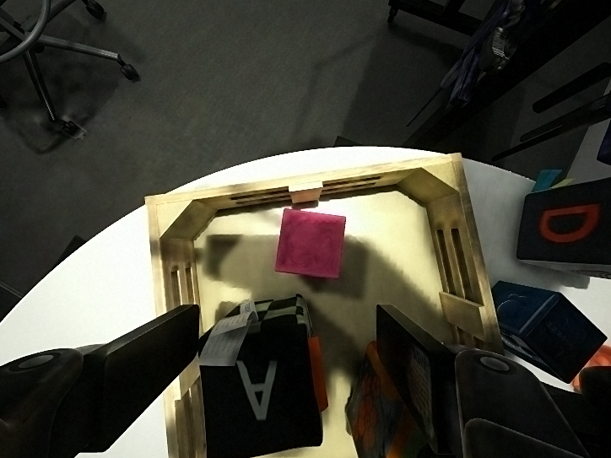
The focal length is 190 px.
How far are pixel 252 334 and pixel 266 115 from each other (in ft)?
3.648

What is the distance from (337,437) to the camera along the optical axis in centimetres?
19.8

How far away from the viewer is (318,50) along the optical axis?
1032mm

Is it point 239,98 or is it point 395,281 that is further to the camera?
point 239,98

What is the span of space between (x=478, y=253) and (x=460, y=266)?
24 millimetres

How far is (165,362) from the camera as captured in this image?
0.063 m

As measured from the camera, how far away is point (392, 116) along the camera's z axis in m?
1.004

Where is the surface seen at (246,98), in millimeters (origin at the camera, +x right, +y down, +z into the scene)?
(-306, -690, 1009)

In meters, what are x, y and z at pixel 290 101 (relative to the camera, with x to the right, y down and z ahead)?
(-0.074, -0.675, 1.008)

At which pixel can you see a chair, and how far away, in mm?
[30, 36], 736 mm

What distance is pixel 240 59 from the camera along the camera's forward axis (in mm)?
1026

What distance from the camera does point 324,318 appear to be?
0.206 m

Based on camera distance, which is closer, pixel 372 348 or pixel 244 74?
pixel 372 348

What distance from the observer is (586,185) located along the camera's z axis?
0.165 meters

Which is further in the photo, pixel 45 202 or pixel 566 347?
pixel 45 202

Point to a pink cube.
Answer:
(306, 253)

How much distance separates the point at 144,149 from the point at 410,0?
5.007 ft

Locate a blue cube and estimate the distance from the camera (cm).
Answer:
(542, 336), 16.0 cm

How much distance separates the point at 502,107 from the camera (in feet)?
3.317

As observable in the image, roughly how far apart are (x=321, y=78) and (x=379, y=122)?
39.7 centimetres
